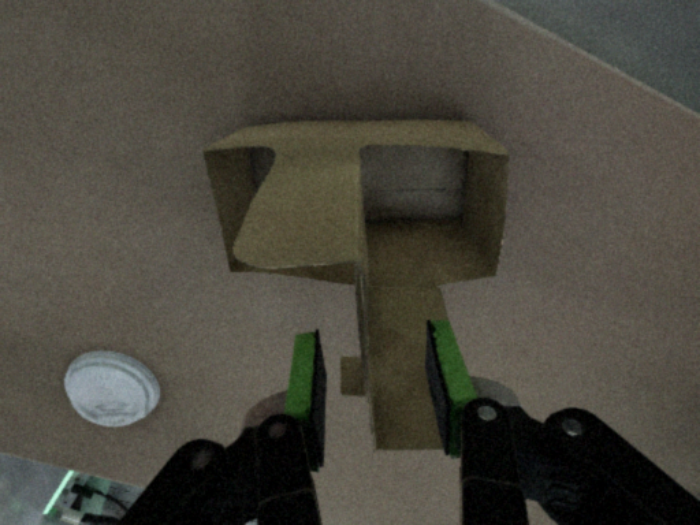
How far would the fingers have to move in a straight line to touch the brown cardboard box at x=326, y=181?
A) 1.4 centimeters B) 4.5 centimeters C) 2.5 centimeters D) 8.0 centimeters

D

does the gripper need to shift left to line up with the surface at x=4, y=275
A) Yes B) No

A

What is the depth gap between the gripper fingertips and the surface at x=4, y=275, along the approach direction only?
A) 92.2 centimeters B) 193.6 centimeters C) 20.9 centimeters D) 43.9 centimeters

C

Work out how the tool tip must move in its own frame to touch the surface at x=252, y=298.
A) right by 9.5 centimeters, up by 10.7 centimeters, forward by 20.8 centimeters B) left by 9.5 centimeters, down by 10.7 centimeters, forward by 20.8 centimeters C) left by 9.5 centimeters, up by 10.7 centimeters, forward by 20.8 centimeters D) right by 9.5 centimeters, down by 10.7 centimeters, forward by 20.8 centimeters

B

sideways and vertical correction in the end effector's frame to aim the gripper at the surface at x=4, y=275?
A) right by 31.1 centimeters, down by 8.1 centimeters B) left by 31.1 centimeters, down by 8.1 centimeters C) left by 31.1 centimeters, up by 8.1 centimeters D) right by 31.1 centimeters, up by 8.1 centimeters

B

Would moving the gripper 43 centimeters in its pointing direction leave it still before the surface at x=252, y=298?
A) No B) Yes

A

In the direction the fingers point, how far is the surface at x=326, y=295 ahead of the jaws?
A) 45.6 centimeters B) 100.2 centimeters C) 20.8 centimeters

C

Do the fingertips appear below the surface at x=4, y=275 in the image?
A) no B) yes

B

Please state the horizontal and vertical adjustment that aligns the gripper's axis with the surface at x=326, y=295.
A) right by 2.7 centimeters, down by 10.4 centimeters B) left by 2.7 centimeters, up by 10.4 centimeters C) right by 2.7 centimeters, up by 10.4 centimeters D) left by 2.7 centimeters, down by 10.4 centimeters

D

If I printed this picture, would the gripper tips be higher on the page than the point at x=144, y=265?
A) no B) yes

A

